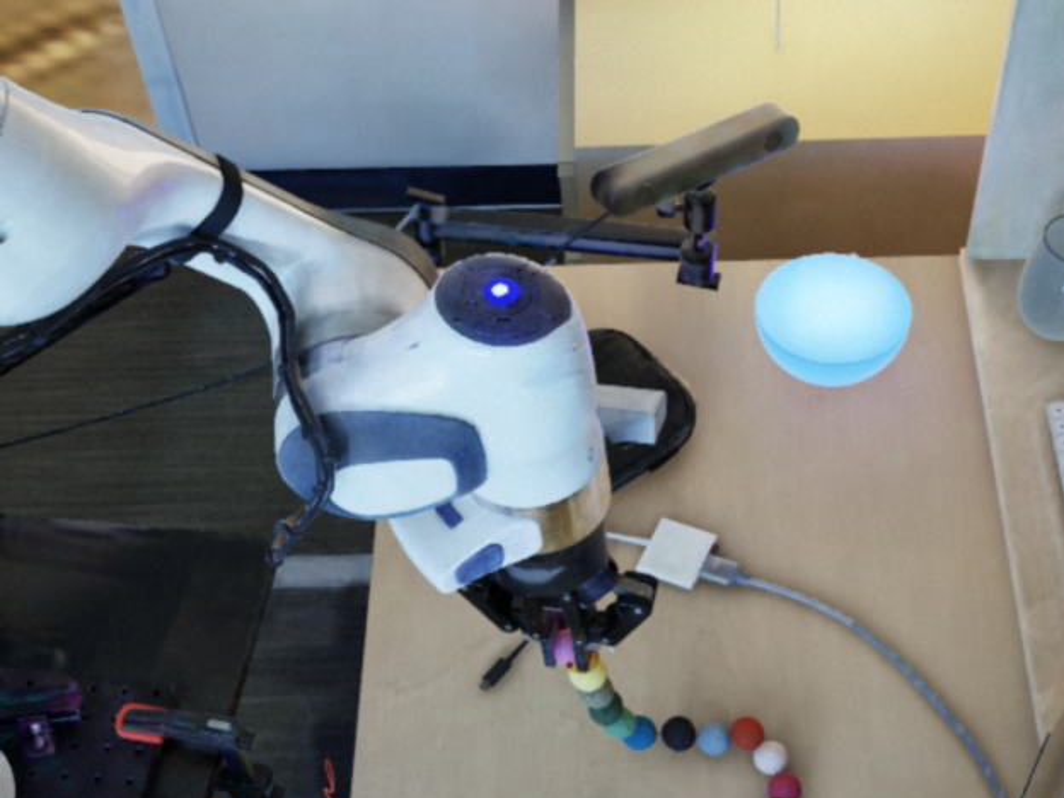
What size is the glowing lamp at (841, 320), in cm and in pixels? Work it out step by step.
Real size ≈ 13.9 cm
Edges: (755, 320), (910, 320)
Apparent size = 910 − 755 = 155 px
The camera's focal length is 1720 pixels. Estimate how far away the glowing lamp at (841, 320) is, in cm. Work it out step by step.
Distance = focal length × real size ÷ apparent size = 1720 × 13.9 ÷ 155 = 154.2 cm
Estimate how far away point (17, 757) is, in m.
1.316
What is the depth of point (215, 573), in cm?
142.9
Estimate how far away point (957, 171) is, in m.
1.904
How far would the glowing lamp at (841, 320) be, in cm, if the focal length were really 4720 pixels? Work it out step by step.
Distance = focal length × real size ÷ apparent size = 4720 × 13.9 ÷ 155 = 423.3 cm
